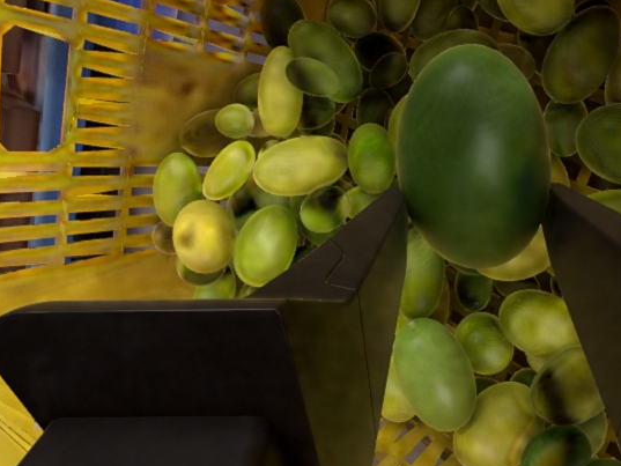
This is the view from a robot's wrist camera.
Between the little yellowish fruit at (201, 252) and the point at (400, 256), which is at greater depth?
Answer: little yellowish fruit at (201, 252)
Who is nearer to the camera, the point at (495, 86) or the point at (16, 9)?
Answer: point at (495, 86)
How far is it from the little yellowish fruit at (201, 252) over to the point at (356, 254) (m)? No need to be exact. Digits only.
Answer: 0.23
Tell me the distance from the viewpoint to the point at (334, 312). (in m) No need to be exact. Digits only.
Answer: 0.05
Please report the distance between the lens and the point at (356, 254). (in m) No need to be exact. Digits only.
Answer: 0.07
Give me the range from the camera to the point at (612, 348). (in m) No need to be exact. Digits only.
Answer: 0.07
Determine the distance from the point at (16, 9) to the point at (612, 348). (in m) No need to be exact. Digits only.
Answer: 0.32
